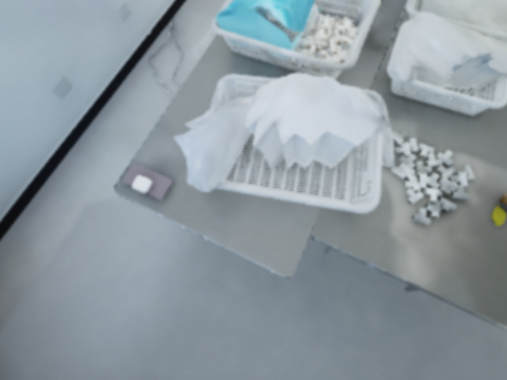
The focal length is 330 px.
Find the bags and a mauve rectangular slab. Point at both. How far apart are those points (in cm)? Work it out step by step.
Bags: pixel (284, 122), depth ≈ 86.3 cm
Mauve rectangular slab: pixel (156, 192), depth ≈ 100.5 cm
Gap in the image plane ≈ 42.7 cm
Depth gap = 100.5 - 86.3 = 14.2 cm
Straight-line distance = sqrt(gap in the image plane^2 + depth gap^2) = sqrt(42.7^2 + 14.2^2) = 45.0 cm
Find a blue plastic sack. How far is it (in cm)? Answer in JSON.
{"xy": [295, 2], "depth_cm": 103.7}
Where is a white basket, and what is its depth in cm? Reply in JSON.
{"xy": [374, 190], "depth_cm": 82.5}
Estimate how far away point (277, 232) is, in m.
0.936
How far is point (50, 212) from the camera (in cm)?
182.6
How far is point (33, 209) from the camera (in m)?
1.841
